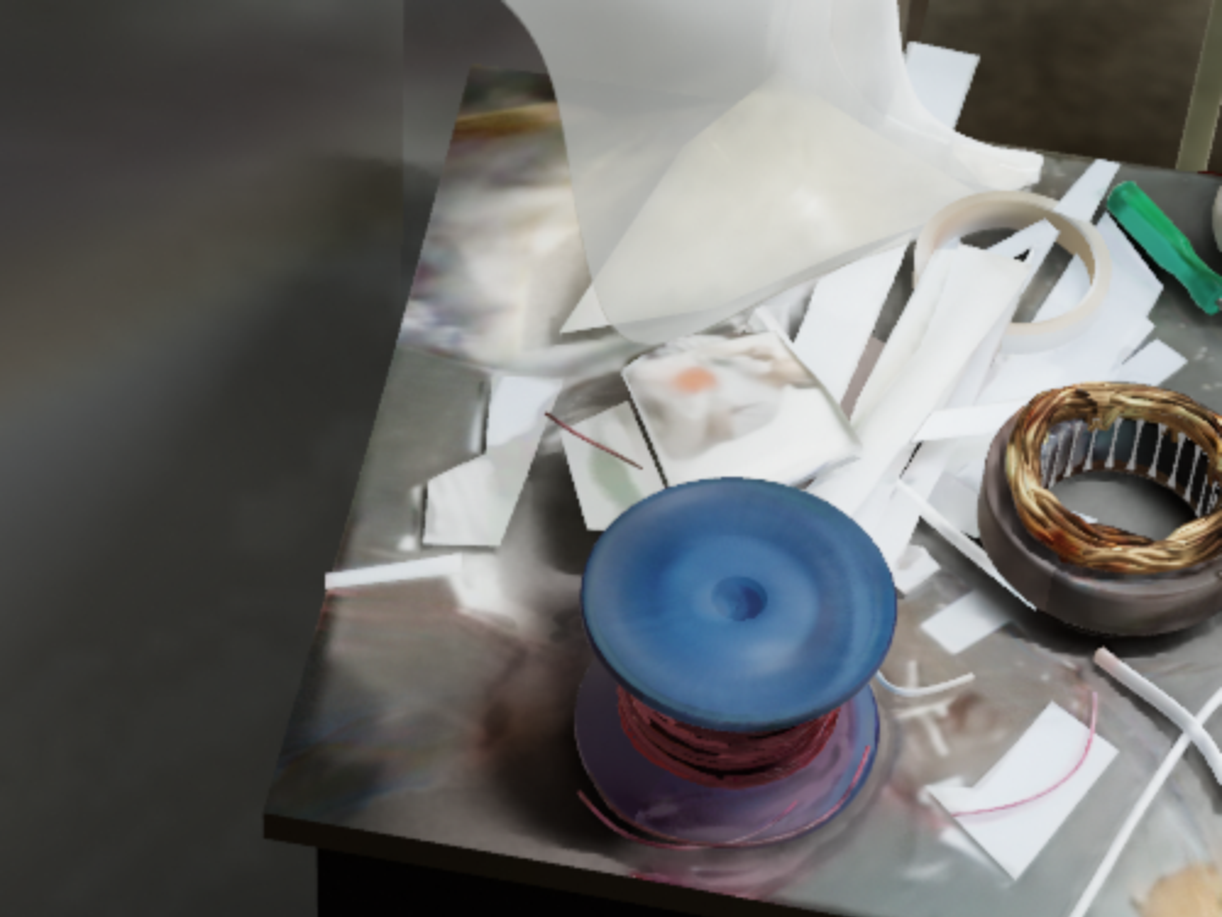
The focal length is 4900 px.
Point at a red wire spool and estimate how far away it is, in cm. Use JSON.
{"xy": [709, 695], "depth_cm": 216.0}
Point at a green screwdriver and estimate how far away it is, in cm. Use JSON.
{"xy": [1201, 277], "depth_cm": 242.1}
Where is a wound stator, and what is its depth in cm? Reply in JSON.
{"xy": [1052, 544], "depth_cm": 226.3}
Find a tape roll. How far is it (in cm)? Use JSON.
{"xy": [986, 216], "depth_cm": 245.8}
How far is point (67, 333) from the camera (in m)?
2.814
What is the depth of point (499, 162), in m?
2.491
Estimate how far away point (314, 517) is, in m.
2.898
